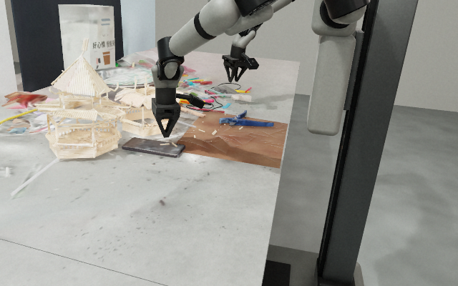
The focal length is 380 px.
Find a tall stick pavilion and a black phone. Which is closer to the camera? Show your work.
Tall stick pavilion: pixel (93, 139), depth ~ 98.7 cm
Black phone: pixel (144, 146), depth ~ 108.6 cm
Depths: 98.7 < 108.6
Closer to the camera: tall stick pavilion
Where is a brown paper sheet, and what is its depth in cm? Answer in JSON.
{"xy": [264, 151], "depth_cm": 113.4}
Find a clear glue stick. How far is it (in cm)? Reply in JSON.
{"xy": [18, 189], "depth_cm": 83.0}
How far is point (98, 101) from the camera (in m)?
1.076
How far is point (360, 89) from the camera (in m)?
1.070
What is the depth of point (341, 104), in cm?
106.2
